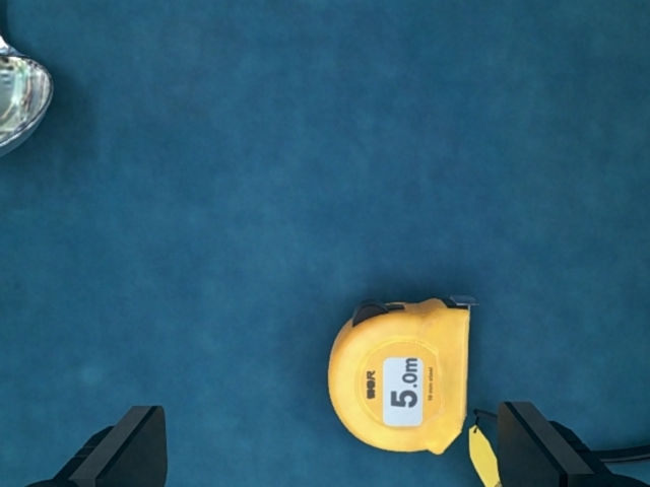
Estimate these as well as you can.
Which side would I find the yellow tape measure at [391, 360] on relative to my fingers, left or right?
From what I can see, right.
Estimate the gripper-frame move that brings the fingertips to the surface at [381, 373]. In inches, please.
In the end effector's own frame, reaching the surface at [381, 373] takes a move of 0.8 in to the right, 0.7 in down and 3.5 in forward.
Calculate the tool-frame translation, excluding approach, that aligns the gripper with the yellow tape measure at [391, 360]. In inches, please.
Go 1.0 in to the right and 0.4 in down.
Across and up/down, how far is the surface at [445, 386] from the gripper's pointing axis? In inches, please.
The alignment correction needed for the surface at [445, 386] in the gripper's frame is 1.9 in to the right and 0.9 in down.
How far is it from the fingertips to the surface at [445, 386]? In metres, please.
That's about 0.101 m.
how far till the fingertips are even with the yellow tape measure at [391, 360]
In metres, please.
It's 0.088 m.
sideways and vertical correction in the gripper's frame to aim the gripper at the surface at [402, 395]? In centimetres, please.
The alignment correction needed for the surface at [402, 395] in the tool frame is 3.1 cm to the right and 2.6 cm down.
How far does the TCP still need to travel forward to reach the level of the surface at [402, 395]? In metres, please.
About 0.087 m, forward only.
